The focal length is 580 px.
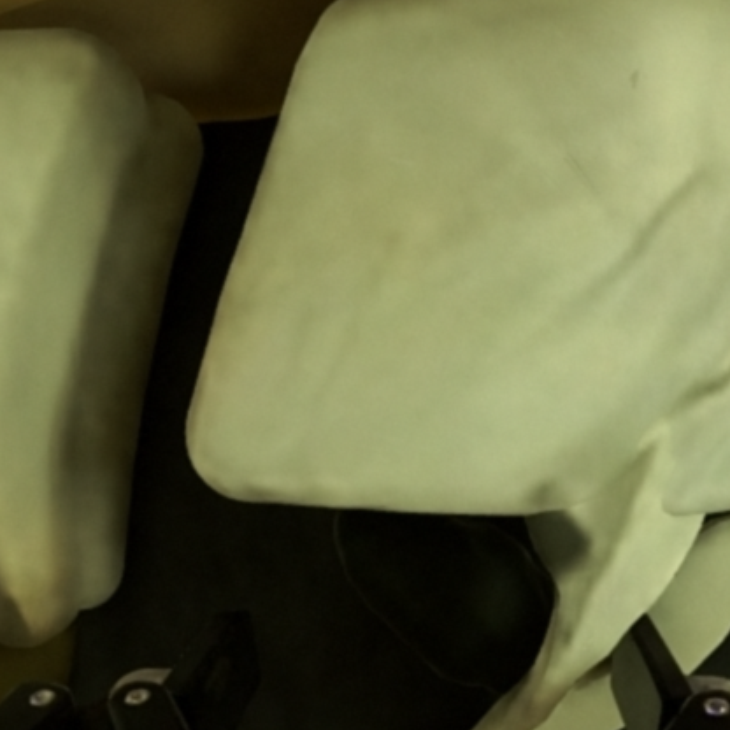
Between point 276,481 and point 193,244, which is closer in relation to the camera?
point 276,481

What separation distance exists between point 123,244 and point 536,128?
0.526ft

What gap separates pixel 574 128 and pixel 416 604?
112 millimetres

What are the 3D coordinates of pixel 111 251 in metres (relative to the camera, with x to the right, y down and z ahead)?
(-0.093, -0.042, 0.199)

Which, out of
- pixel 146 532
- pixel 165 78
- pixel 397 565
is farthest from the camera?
pixel 146 532

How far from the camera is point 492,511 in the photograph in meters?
0.101

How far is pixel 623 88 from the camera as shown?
0.092 m

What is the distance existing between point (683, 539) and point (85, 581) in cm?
22.6

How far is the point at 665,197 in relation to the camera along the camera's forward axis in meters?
0.091

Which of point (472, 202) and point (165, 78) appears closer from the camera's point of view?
point (472, 202)

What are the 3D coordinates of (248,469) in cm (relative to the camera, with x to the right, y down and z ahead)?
(-2.2, 1.9, 10.9)

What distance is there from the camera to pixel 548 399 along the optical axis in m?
0.099

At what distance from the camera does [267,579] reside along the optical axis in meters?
0.227

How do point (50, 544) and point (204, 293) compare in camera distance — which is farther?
point (204, 293)

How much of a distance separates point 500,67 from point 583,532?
0.091 meters

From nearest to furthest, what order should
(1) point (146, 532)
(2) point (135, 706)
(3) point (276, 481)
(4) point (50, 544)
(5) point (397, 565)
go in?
(2) point (135, 706) → (3) point (276, 481) → (5) point (397, 565) → (4) point (50, 544) → (1) point (146, 532)

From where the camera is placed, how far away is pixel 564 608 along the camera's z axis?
100mm

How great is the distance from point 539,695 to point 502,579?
3.7 centimetres

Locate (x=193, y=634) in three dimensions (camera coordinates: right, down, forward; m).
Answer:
(-0.083, 0.121, 0.242)

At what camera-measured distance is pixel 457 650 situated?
5.25 inches

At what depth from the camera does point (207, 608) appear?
0.241 meters

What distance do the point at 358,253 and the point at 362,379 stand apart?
2.4cm

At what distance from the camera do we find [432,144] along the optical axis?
10.7cm
